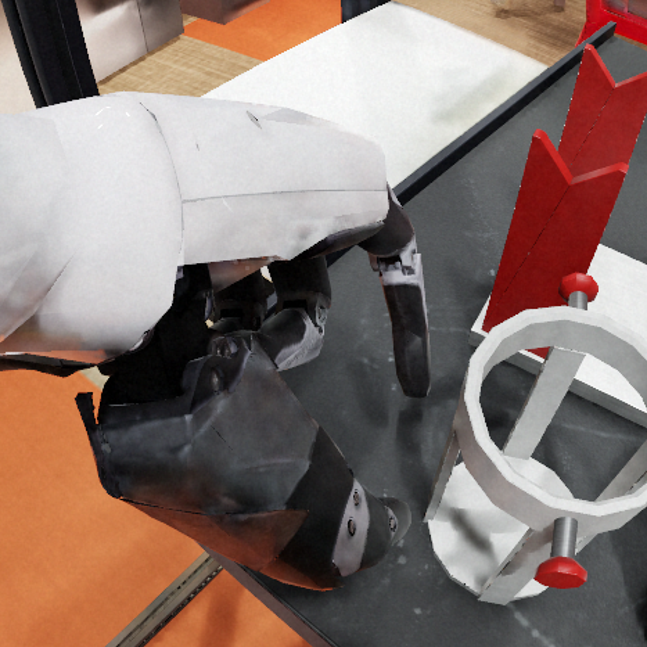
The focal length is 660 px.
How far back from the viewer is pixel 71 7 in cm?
30.2

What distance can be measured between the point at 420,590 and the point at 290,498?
0.448 ft

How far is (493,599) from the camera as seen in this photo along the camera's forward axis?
0.213 metres

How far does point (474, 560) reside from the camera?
0.224m

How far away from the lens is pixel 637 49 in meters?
0.466

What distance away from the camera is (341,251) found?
0.318 meters

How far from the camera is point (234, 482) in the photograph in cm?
9.4

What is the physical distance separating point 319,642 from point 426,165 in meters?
0.244

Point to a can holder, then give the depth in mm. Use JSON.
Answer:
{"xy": [496, 532], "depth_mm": 230}

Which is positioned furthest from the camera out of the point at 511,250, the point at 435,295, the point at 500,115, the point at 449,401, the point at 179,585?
the point at 179,585

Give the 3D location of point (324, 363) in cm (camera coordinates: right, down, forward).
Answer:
(0.1, 1.7, 28.2)

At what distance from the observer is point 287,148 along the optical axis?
4.04 inches

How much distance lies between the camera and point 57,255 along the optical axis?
7.3 centimetres

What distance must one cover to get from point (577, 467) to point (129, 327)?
217 mm

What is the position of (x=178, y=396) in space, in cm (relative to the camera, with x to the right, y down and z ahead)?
(-2.1, 1.1, 9.3)

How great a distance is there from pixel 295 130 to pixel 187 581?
0.883 metres

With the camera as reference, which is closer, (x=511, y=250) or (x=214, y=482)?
(x=214, y=482)

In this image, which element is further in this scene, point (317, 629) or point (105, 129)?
point (317, 629)
